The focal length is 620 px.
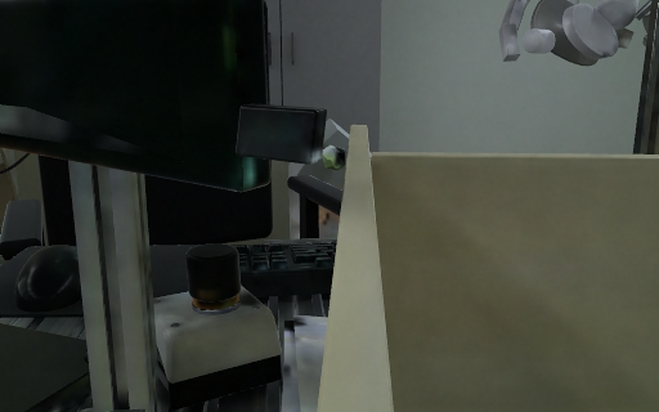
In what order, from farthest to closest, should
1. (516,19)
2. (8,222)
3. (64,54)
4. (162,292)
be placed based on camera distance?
(8,222), (516,19), (162,292), (64,54)

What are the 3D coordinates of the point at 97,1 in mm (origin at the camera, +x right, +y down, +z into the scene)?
(-81, -71, 217)

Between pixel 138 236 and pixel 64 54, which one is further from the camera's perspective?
pixel 138 236

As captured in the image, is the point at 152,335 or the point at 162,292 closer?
the point at 152,335

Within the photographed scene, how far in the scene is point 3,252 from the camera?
90.7cm

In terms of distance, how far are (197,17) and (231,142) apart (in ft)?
0.138

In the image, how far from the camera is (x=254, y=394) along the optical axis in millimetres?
412

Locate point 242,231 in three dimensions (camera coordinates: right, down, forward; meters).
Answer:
(-0.204, 0.059, 1.450)

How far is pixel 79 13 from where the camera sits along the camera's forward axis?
8.65 inches

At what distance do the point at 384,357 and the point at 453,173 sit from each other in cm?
21.4

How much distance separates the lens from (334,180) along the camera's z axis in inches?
67.34

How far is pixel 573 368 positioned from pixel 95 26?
28.7 centimetres

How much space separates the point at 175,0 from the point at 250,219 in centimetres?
125.6

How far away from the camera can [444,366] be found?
1.111 ft

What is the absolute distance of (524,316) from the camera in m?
0.329

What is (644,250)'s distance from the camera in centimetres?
31.6

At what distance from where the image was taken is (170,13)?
0.688 ft
